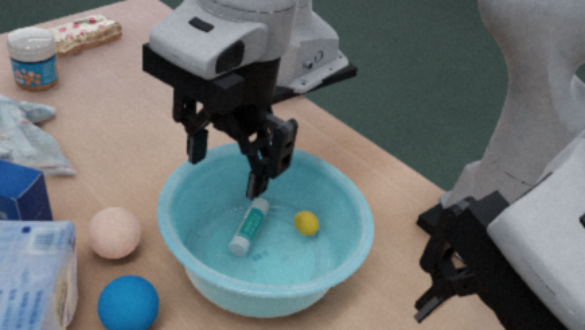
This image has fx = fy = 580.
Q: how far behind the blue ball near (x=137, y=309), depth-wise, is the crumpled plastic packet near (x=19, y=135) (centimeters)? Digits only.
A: 20.2
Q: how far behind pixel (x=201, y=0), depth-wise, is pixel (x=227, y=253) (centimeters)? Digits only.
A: 23.9
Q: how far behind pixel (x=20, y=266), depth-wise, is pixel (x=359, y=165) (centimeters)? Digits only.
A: 32.9
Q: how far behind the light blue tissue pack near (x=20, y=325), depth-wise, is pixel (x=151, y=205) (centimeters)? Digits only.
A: 25.5
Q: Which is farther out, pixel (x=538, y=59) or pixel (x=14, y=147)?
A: pixel (x=14, y=147)
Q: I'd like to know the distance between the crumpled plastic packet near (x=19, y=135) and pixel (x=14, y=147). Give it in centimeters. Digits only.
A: 2.5
